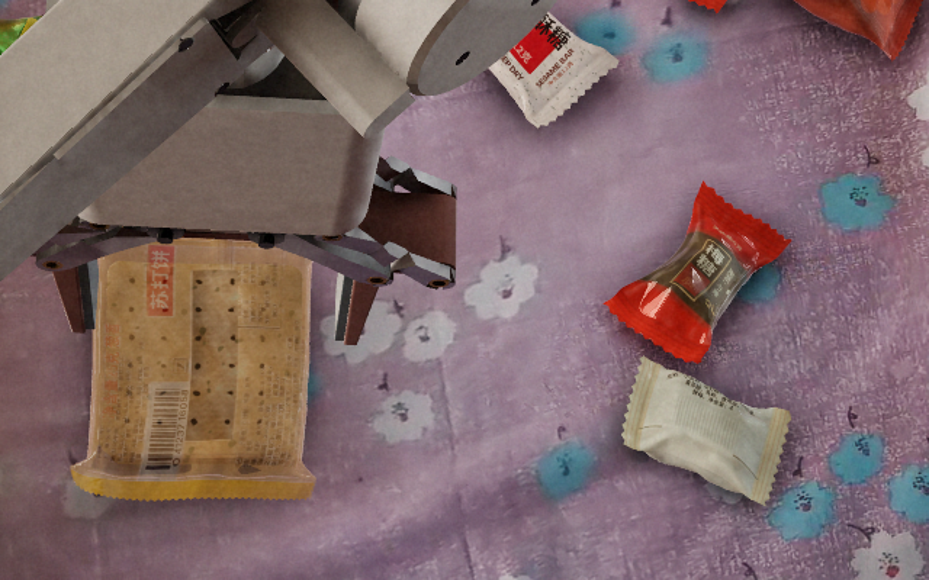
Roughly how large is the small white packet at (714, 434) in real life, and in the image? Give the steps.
Physical size ≈ 5.5 cm
Endpoints: (630, 402), (780, 459)
Size in the image = sqrt((780 - 630)^2 + (459 - 402)^2) = 160 px
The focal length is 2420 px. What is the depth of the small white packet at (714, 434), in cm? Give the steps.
Distance from the camera = focal length * physical size / size in the image = 2420 * 5.5 / 160 = 83.2 cm
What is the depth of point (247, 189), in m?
0.641
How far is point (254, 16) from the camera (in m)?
0.469
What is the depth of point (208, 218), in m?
0.660
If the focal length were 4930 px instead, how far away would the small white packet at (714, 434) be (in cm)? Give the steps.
Distance from the camera = focal length * physical size / size in the image = 4930 * 5.5 / 160 = 169.5 cm
